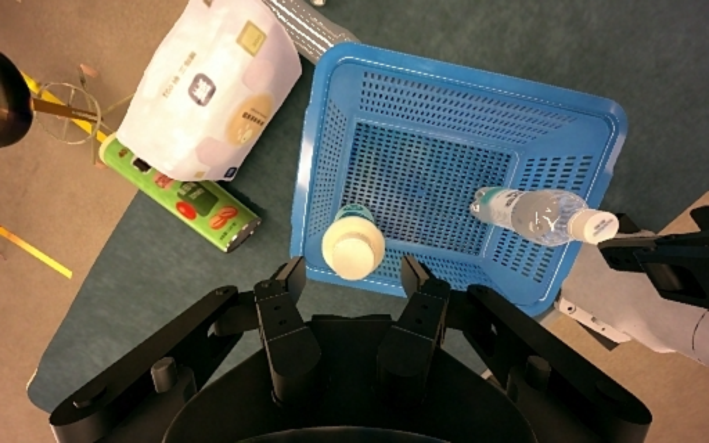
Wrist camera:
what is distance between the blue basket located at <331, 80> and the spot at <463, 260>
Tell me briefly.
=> Best guess: 32.8 centimeters.
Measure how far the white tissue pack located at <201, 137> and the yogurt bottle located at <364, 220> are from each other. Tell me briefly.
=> Roughly 19.9 centimeters in a straight line.
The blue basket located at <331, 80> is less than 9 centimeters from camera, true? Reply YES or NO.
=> NO.
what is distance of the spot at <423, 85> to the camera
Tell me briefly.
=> It's 23.0 centimeters away.
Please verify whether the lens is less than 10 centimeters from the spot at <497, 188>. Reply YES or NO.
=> NO.
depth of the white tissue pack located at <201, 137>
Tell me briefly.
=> It's about 22.7 centimeters away.
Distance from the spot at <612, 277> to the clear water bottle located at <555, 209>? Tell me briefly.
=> Just about 21.7 centimeters.
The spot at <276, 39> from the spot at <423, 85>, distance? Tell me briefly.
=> I'd say 16.2 centimeters.
